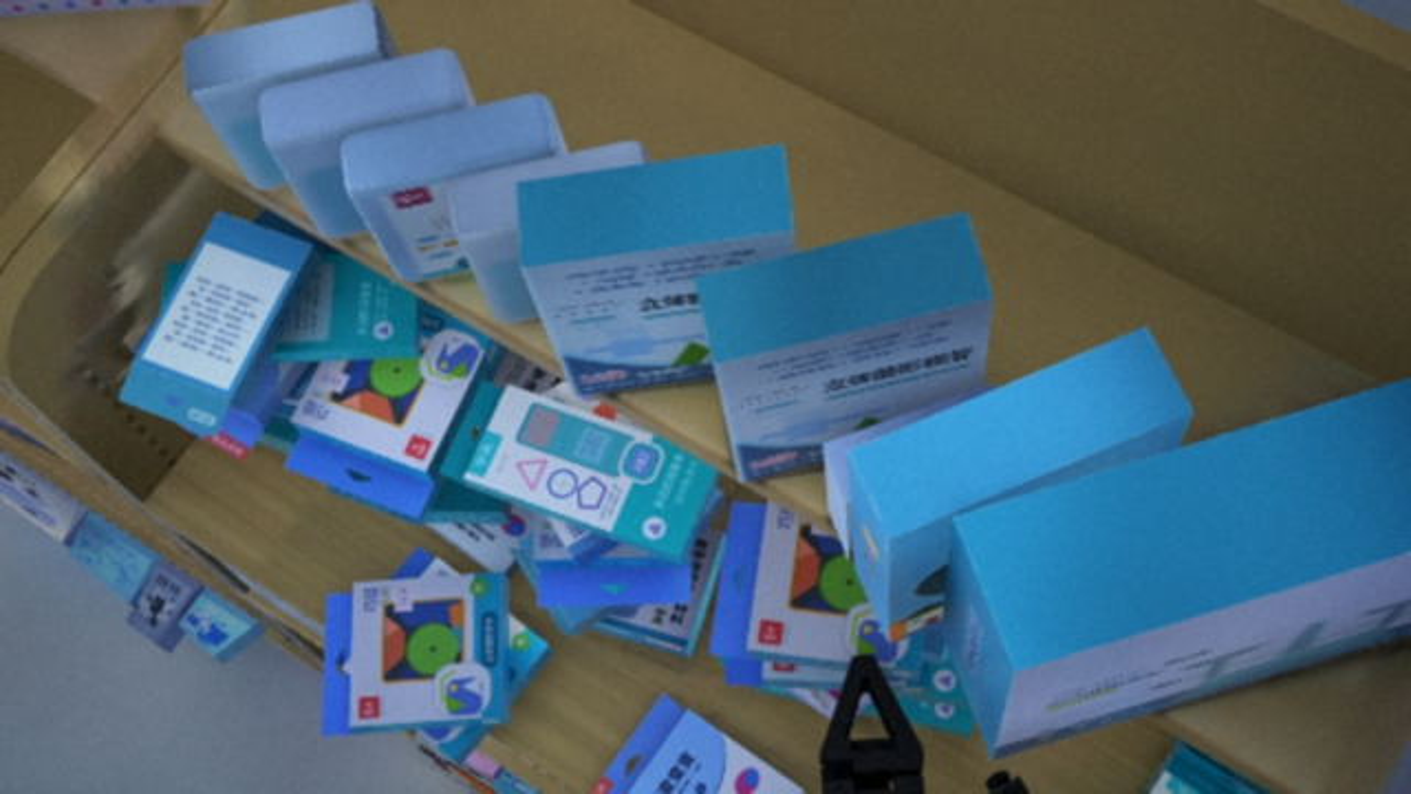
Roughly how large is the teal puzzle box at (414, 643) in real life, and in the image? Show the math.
Physical size ≈ 11.9 cm
Edge pixels: (410, 577), (420, 729)
Apparent size = sqrt((420 - 410)^2 + (729 - 577)^2) = 152 px
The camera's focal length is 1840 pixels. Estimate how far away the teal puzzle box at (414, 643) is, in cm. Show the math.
Depth = focal length * physical size / apparent size = 1840 * 11.9 / 152 = 144.1 cm
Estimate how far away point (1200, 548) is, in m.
0.902
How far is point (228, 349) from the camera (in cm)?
132.3
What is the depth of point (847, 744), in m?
1.207
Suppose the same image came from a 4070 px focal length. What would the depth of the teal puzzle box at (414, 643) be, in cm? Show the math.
Depth = focal length * physical size / apparent size = 4070 * 11.9 / 152 = 318.6 cm
